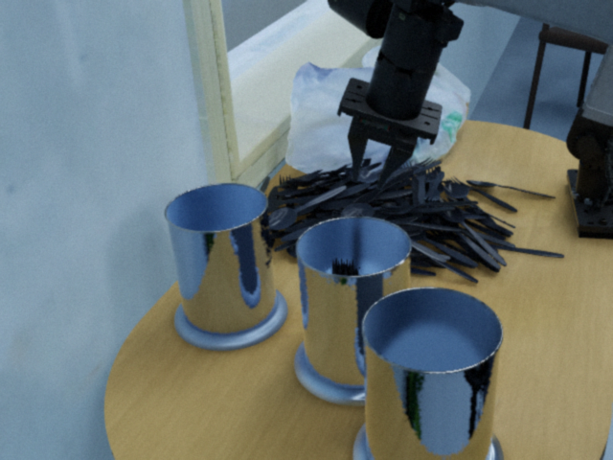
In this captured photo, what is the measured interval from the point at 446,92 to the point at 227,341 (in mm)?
769

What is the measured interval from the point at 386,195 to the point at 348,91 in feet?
1.462

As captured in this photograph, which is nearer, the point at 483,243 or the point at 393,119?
the point at 393,119

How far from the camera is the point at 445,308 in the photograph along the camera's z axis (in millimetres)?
736

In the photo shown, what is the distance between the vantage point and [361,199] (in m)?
1.150

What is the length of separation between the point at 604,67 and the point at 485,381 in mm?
605

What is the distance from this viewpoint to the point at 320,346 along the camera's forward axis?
2.701 ft

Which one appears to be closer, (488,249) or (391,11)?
(391,11)

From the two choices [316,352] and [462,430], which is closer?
[462,430]

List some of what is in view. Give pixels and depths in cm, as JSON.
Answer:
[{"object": "silver metal container", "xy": [216, 316], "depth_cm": 91.8}]

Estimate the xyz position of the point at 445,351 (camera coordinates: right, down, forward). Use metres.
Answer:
(0.145, 0.126, 0.762)

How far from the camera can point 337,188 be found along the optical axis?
117.9cm

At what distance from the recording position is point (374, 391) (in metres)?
0.677

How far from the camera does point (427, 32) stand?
0.657 m

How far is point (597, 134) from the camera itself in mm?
1087

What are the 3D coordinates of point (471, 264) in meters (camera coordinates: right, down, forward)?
(0.236, 0.049, 1.042)

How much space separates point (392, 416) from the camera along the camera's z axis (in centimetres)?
66.7

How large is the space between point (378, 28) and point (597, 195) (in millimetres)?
591
